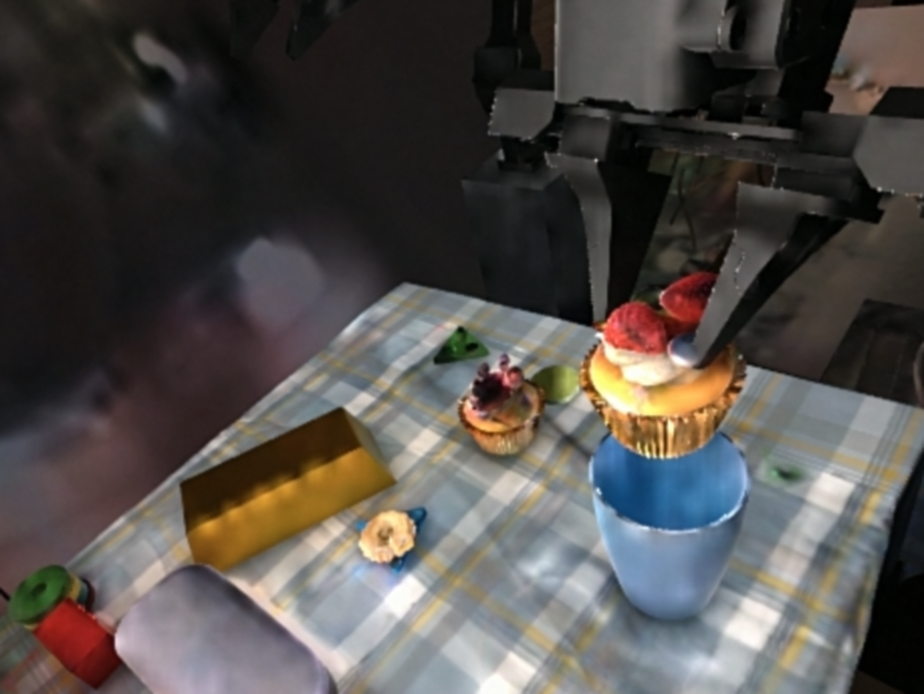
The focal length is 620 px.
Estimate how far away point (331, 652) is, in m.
0.398
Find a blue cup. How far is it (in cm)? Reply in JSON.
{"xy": [672, 557], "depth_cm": 30.1}
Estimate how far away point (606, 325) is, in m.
0.260
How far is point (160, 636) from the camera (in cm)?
39.4
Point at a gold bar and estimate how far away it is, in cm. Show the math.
Position in the image: (218, 515)
Edge pixels: (185, 535), (374, 440)
Apparent size = √((374 - 185)² + (535 - 440)²) = 212 px
Physical size ≈ 15.5 cm
Distance from the camera = focal length · physical size / apparent size = 620 · 15.5 / 212 = 45.3 cm
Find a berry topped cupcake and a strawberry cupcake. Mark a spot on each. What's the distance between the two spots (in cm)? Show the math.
Berry topped cupcake: pixel (485, 404), depth ≈ 45.3 cm
Strawberry cupcake: pixel (650, 372), depth ≈ 24.6 cm
Offset across the image ≈ 5.2 cm
Depth offset = 45.3 - 24.6 = 20.7 cm
Straight-line distance = √(offset across the image² + depth offset²) = √(5.2² + 20.7²) = 21.3 cm
